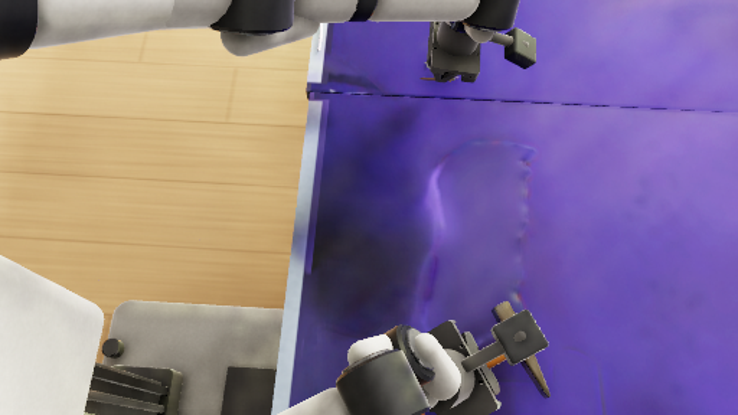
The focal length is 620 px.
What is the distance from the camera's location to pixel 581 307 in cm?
81.8

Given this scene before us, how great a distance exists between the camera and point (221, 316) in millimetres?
1378

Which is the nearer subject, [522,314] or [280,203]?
[522,314]

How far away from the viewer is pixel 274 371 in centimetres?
132.4

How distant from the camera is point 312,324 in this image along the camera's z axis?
817mm

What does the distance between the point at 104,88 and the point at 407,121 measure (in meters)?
1.262

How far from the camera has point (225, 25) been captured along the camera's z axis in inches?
19.56

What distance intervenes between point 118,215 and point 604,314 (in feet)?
4.352

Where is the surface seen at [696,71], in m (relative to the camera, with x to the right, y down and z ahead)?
(0.500, -0.208, 0.948)

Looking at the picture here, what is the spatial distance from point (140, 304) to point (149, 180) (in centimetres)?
44.9

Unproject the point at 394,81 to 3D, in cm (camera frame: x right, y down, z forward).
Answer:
(3.9, -19.3, 95.3)

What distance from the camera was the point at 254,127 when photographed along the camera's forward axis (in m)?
1.782

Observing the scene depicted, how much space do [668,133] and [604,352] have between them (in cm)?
34.3

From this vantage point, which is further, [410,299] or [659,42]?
[659,42]

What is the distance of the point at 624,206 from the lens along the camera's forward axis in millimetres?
869

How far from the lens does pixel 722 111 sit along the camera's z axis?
3.022ft

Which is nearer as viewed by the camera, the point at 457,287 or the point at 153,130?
the point at 457,287
